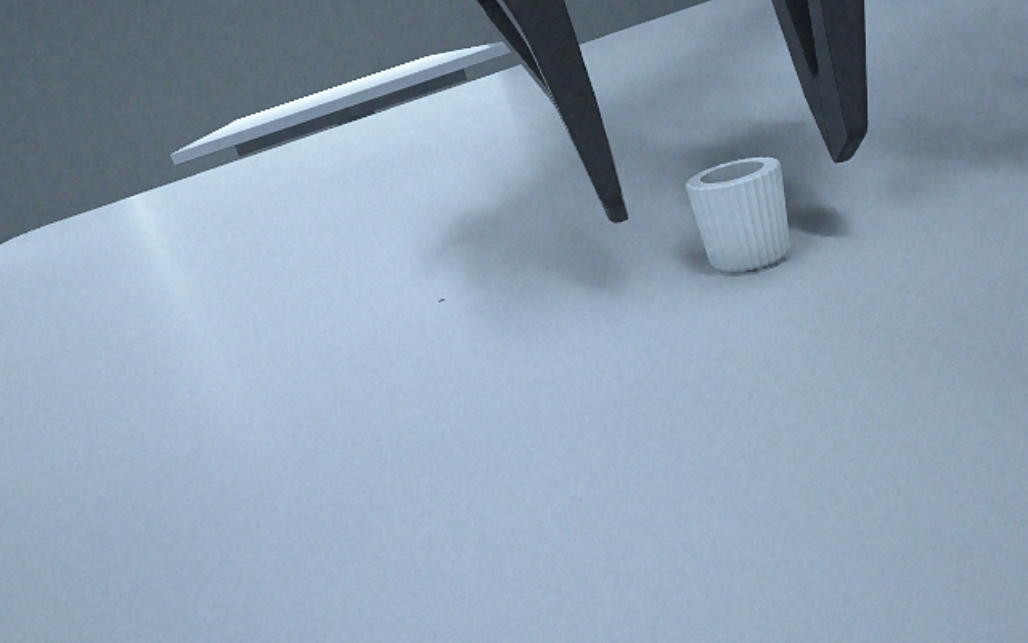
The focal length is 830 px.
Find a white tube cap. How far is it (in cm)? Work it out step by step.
Pixel: (723, 196)
Opposite edges: (697, 224), (785, 206)
Size in pixels = sqrt((785 - 697)^2 + (224 - 206)^2) = 90 px
Actual size: about 1.5 cm
Distance = focal length * actual size / size in pixels = 830 * 1.5 / 90 = 13.8 cm
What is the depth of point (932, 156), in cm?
17.3
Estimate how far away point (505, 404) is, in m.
0.125
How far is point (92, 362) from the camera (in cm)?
23.2
